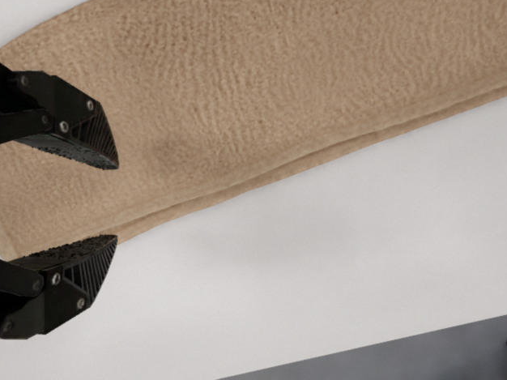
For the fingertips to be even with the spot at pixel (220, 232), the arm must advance 6.9 centimeters.
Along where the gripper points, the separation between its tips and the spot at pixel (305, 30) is 1.1 centimeters.
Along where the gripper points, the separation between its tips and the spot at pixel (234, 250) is 7.7 centimeters.
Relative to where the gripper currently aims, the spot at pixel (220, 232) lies 6.7 centimeters right and 2.7 centimeters down.
